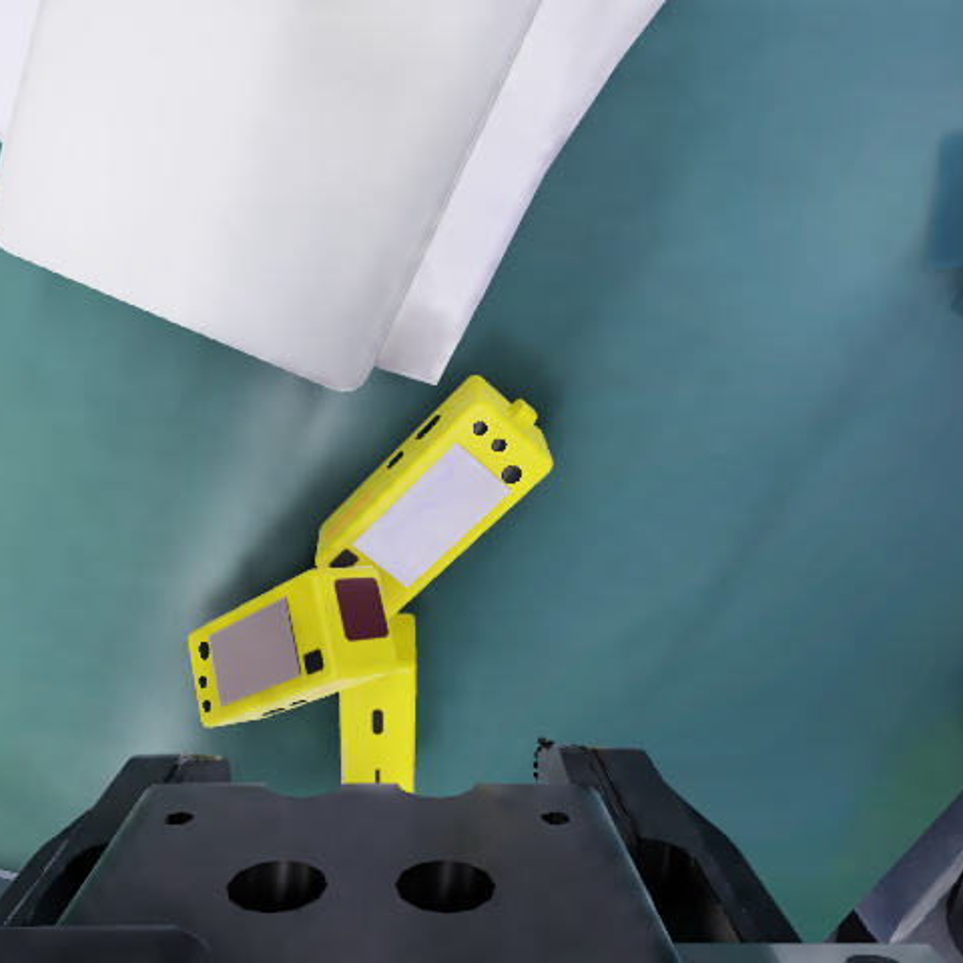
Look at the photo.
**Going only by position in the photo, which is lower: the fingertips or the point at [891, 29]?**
the fingertips

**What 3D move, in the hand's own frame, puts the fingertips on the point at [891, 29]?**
107mm to the right, then 139mm up, then 61mm forward

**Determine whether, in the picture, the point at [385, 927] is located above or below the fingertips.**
below

